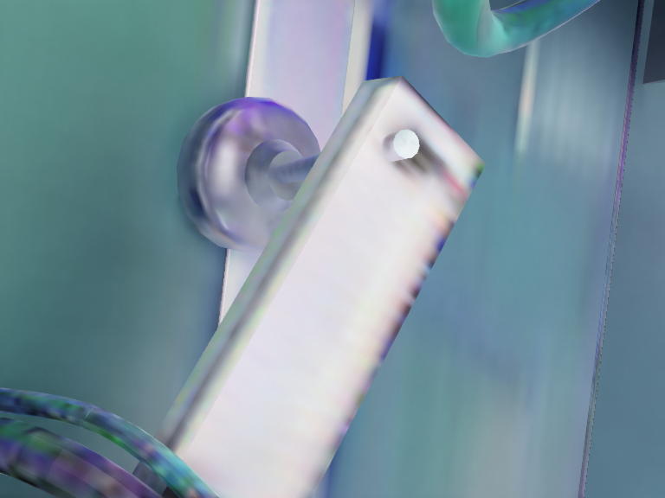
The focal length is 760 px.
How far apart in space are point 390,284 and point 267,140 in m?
0.089

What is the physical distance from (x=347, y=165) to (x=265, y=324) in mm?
39

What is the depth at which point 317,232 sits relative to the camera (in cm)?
16.2

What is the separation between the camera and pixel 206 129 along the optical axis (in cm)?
24.2

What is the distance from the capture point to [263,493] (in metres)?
0.161

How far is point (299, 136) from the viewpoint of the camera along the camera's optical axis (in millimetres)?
255

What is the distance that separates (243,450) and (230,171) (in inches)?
4.22

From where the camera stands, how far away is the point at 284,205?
246 mm

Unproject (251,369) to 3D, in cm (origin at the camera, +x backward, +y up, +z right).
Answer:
(-15.6, -2.5, -1.7)

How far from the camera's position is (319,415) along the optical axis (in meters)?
0.167

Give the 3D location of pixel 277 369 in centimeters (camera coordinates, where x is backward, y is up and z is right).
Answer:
(-16.0, -2.5, -1.1)

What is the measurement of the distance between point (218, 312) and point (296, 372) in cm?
11.5

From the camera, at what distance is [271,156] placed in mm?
239

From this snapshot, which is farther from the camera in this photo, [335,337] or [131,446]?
[335,337]

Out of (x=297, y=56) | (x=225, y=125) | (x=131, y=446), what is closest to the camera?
(x=131, y=446)

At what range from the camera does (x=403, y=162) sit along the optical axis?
0.174m

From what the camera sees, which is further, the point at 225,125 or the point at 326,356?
the point at 225,125

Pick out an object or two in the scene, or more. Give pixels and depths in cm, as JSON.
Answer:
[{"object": "cables", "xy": [74, 408], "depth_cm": 15.1}]
